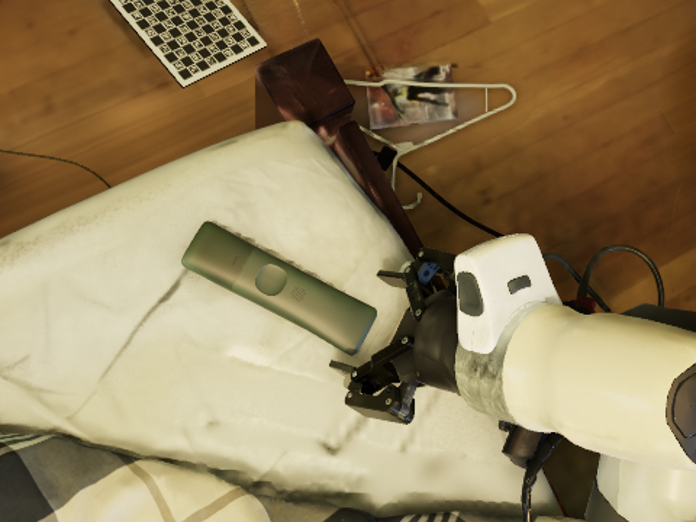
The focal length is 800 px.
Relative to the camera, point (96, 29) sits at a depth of 4.8 feet.
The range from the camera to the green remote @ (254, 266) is 2.4 feet.
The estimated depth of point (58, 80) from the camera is 4.7 feet.
